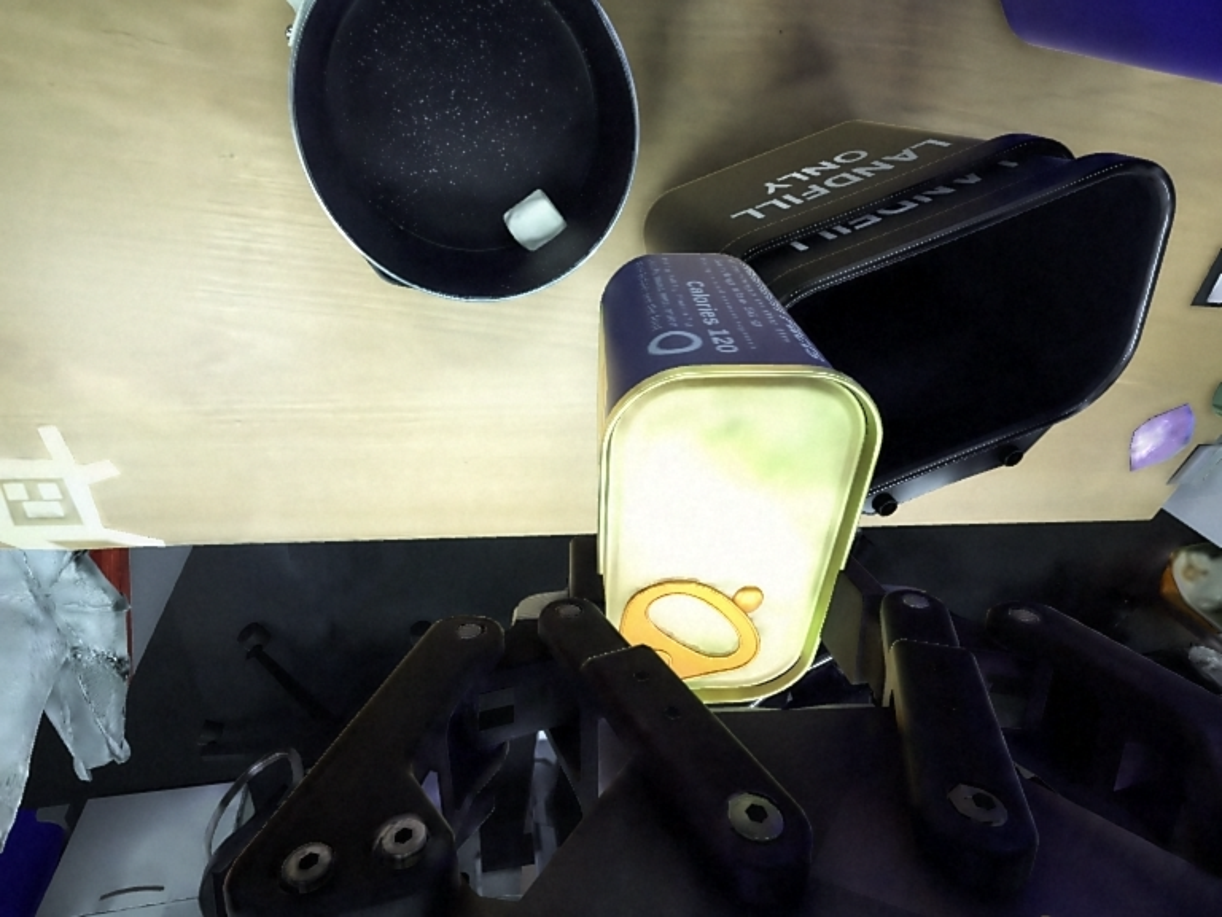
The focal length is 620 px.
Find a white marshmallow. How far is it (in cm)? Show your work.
Location: (535, 230)
Endpoints: (514, 237), (554, 207)
Apparent size = sqrt((554 - 514)^2 + (237 - 207)^2) = 50 px
True size: about 3.0 cm
Distance = focal length * true size / apparent size = 620 * 3.0 / 50 = 37.2 cm
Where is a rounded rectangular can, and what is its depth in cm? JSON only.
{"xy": [742, 542], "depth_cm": 14.1}
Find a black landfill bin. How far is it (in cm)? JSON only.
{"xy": [790, 204], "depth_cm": 30.9}
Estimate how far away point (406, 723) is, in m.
0.089
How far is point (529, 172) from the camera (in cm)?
38.4
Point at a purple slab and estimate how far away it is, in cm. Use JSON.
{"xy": [1170, 438], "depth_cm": 67.6}
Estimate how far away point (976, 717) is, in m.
0.083
